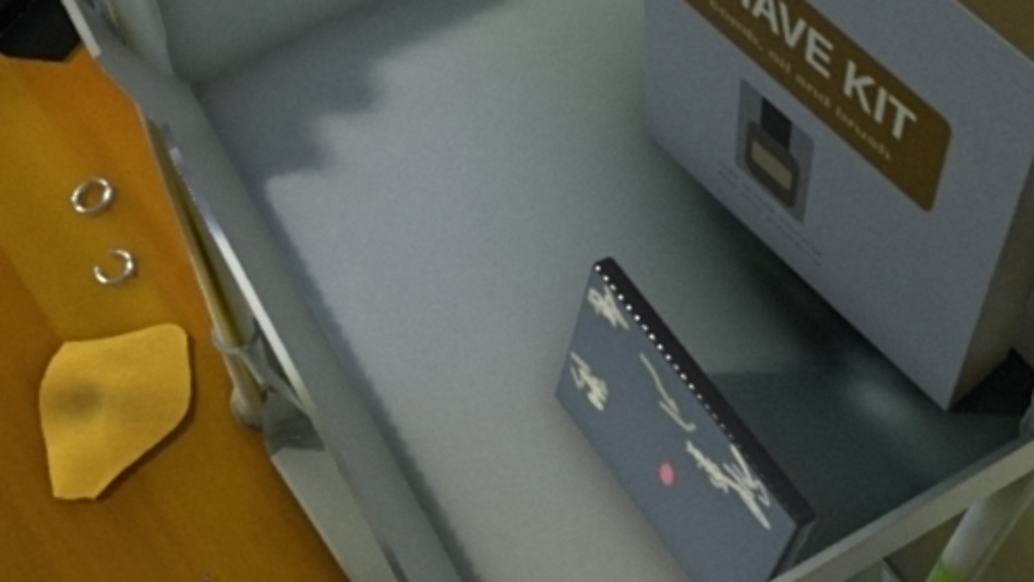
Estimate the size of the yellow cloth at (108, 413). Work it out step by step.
Physical size ≈ 6.8 cm
Opposite edges: (41, 425), (188, 400)
Apparent size = √((188 − 41)² + (425 − 400)²) = 149 px
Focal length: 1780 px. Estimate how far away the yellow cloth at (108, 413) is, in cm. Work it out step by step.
Depth = focal length × physical size / apparent size = 1780 × 6.8 / 149 = 81.2 cm
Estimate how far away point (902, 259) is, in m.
0.499
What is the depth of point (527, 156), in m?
0.590
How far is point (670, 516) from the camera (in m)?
0.507
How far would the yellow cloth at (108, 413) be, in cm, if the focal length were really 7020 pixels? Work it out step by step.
Depth = focal length × physical size / apparent size = 7020 × 6.8 / 149 = 320.4 cm
